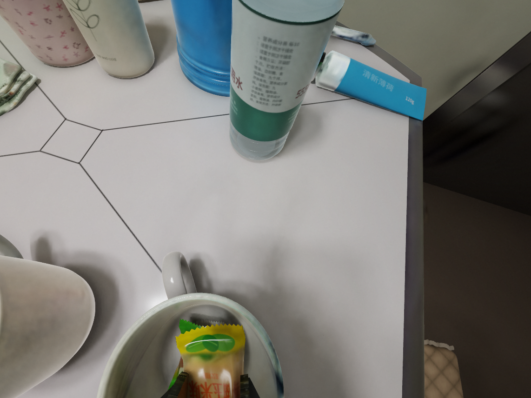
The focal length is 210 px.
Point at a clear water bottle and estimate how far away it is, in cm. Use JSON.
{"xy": [263, 20], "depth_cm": 10.0}
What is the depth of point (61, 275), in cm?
13.2
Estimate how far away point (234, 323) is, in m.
0.156
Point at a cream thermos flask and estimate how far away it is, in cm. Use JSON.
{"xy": [107, 14], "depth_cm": 18.5}
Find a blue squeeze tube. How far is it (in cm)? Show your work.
Pixel: (363, 85)
Opposite edges: (320, 66), (425, 101)
Size in pixels = √((425 - 320)² + (101 - 66)²) = 111 px
True size ≈ 14.0 cm
Depth = focal length × true size / size in pixels = 210 × 14.0 / 111 = 26.5 cm
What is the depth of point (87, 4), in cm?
17.6
